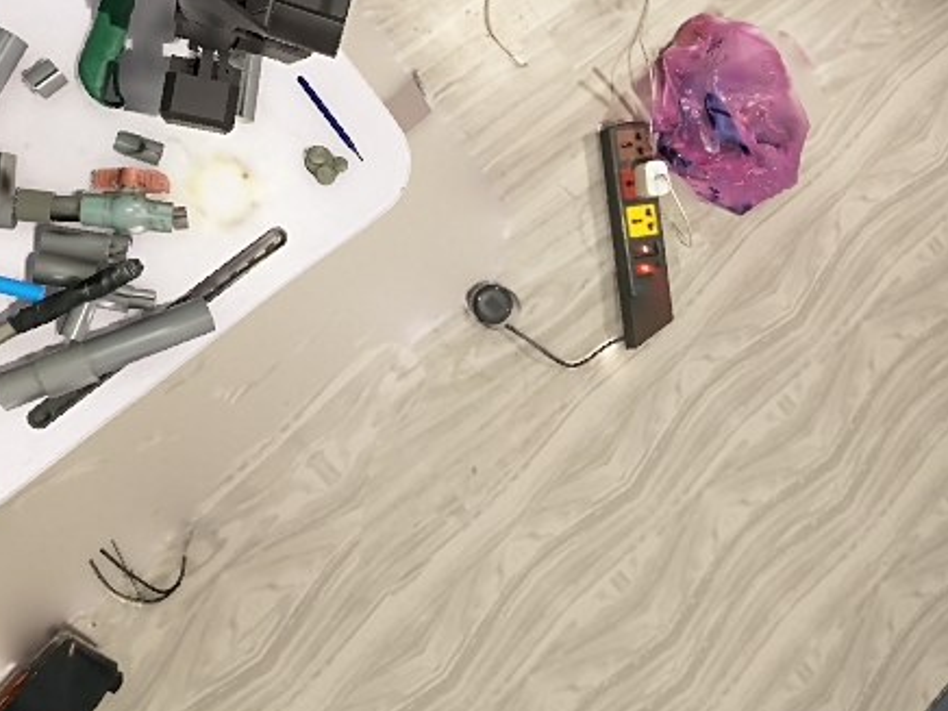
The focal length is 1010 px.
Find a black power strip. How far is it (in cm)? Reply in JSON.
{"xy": [629, 242], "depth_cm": 140.7}
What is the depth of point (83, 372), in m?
0.952
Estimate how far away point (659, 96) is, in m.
1.438
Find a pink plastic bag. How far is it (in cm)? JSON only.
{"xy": [742, 127], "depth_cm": 138.3}
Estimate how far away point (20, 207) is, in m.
0.951
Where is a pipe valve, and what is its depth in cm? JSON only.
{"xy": [42, 205], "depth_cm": 95.5}
